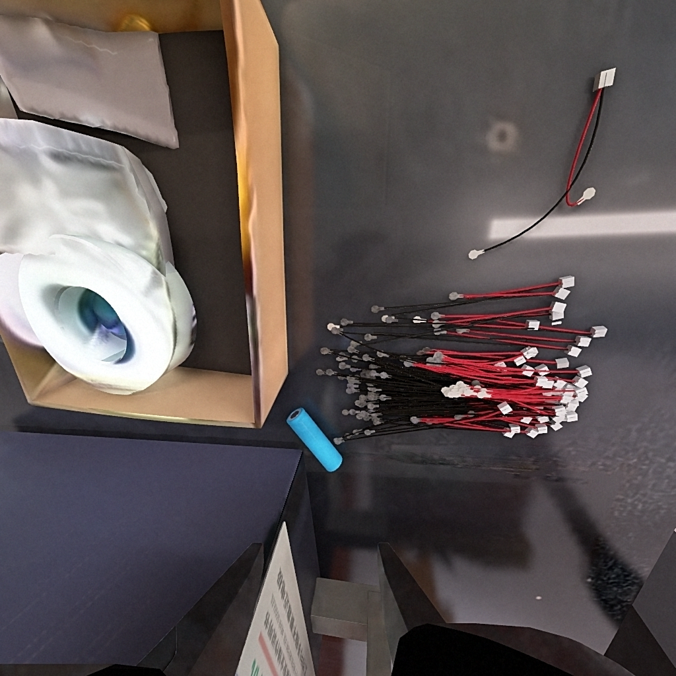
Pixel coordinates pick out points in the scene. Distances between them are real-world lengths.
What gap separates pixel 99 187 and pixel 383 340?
0.487ft

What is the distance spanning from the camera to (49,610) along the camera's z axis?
11.2 centimetres

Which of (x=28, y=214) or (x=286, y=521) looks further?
(x=286, y=521)

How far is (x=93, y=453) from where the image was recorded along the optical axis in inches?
7.78

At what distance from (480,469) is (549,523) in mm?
73

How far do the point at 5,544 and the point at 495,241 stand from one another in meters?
0.303

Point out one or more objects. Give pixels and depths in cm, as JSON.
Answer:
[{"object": "flat plastic bag", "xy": [44, 63], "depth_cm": 10.0}, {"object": "translucent plastic bag", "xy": [129, 205], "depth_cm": 10.9}, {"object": "white roll", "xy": [85, 313], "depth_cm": 13.4}]

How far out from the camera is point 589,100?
106mm

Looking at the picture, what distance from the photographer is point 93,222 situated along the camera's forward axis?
0.106 metres

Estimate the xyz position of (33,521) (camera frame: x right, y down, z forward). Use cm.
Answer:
(-17.7, 10.7, 15.0)

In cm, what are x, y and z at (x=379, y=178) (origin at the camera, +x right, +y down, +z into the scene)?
(2.0, -7.8, 12.6)

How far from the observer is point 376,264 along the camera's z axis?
0.463ft

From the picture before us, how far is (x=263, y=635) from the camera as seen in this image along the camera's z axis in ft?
0.397

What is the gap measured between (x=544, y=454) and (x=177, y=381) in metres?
0.240

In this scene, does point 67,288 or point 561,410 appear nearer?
point 67,288

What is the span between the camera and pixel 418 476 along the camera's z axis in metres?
0.194

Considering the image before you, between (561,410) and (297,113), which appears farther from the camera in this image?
(561,410)

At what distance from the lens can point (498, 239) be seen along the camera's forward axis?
129mm
